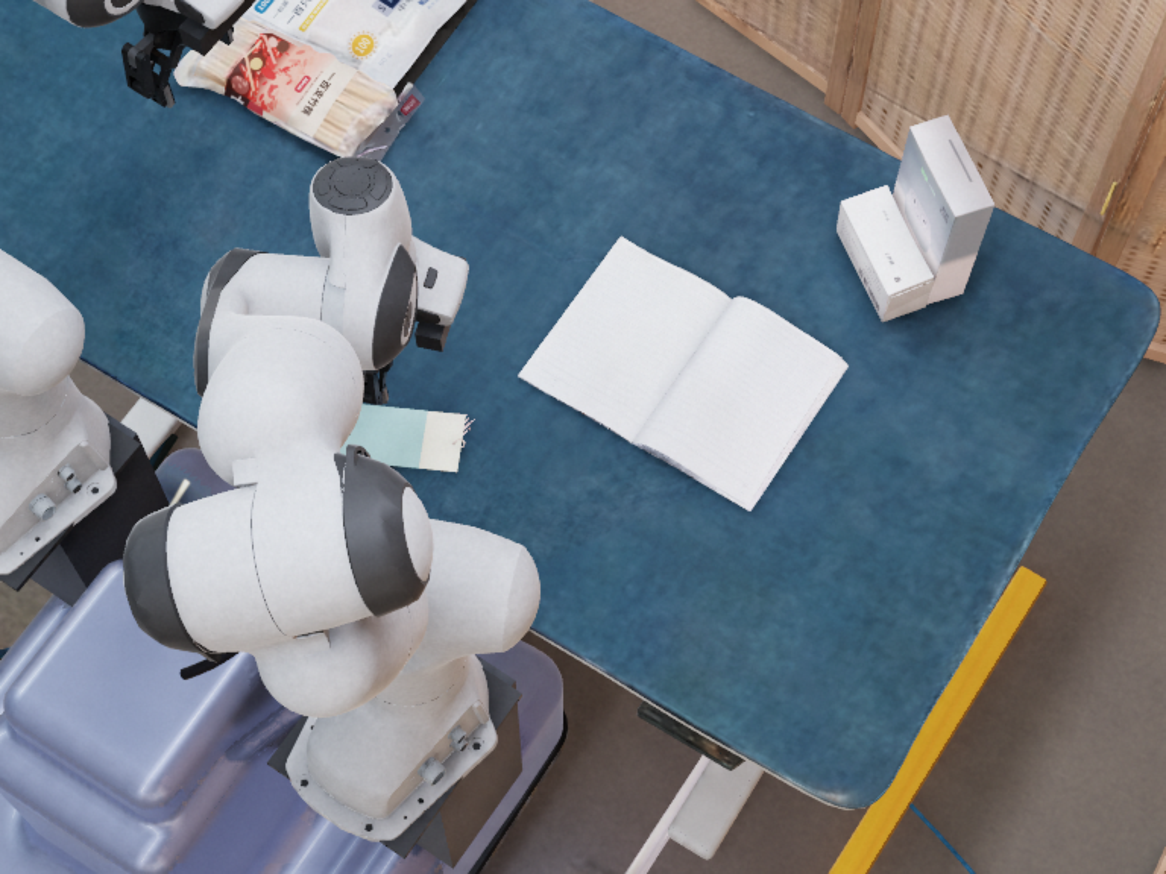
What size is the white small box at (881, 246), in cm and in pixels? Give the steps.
True size ≈ 14.2 cm
Edges: (856, 196), (913, 310)
Size in the image = sqrt((913 - 856)^2 + (310 - 196)^2) = 127 px
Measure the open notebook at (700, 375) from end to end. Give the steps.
True size ≈ 29.7 cm
Edges: (572, 301), (801, 435)
Size in the image = sqrt((801 - 572)^2 + (435 - 301)^2) = 265 px
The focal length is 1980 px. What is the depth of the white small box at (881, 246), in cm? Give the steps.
Distance from the camera = focal length * true size / size in the image = 1980 * 14.2 / 127 = 221.4 cm
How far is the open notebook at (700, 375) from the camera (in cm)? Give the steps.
Distance from the camera = focal length * true size / size in the image = 1980 * 29.7 / 265 = 221.9 cm
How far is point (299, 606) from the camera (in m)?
1.355
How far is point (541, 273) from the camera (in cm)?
223.7
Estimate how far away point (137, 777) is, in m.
1.955
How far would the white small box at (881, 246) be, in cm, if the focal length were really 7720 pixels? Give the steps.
Distance from the camera = focal length * true size / size in the image = 7720 * 14.2 / 127 = 863.2 cm
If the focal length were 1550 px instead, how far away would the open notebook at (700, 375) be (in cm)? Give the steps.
Distance from the camera = focal length * true size / size in the image = 1550 * 29.7 / 265 = 173.7 cm
